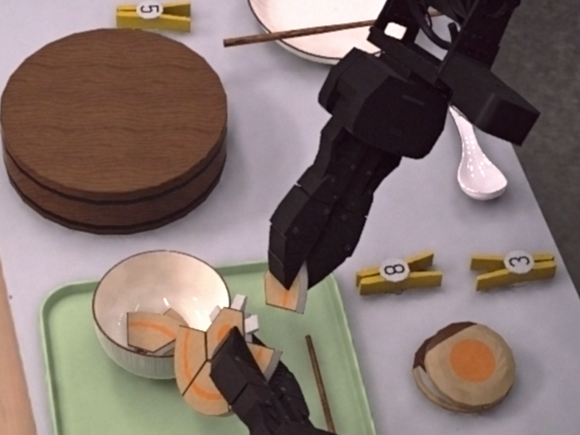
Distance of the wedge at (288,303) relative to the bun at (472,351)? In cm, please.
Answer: I get 24 centimeters.
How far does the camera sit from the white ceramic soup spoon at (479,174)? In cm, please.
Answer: 187 centimeters or so.
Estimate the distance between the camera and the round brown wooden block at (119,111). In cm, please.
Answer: Depth: 182 centimeters.
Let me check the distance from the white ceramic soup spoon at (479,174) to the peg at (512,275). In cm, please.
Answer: It comes to 13 centimeters.
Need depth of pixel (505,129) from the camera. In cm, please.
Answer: It's roughly 141 centimeters from the lens.
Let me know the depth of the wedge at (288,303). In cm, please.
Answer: It's roughly 152 centimeters from the lens.
